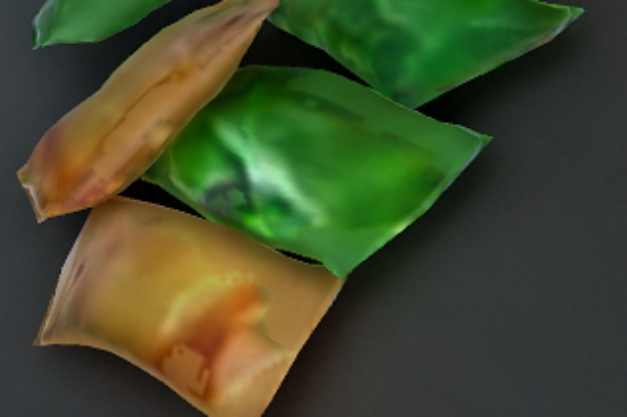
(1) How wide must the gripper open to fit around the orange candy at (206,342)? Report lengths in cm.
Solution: 2.5 cm
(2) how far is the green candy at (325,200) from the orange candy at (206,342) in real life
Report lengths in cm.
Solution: 2.6 cm
